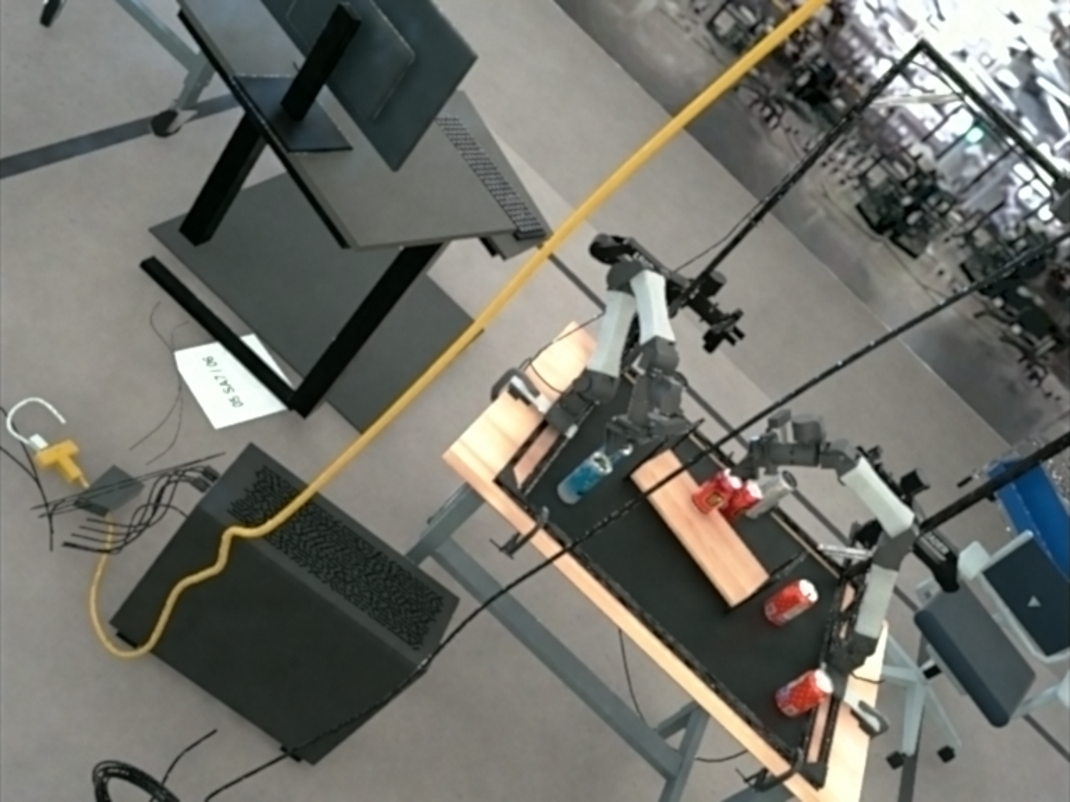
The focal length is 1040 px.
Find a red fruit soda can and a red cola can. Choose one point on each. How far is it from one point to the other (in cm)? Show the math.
Red fruit soda can: pixel (805, 593), depth ≈ 249.5 cm
Red cola can: pixel (719, 490), depth ≈ 251.6 cm
Difference across the image ≈ 32.1 cm
Depth difference = 251.6 − 249.5 = 2.1 cm
Total distance = √(difference across the image² + depth difference²) = √(32.1² + 2.1²) = 32.2 cm
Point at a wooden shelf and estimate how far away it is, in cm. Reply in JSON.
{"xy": [734, 557], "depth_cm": 254.8}
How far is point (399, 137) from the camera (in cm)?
228.7
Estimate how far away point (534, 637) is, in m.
2.88
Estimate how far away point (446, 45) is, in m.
2.16
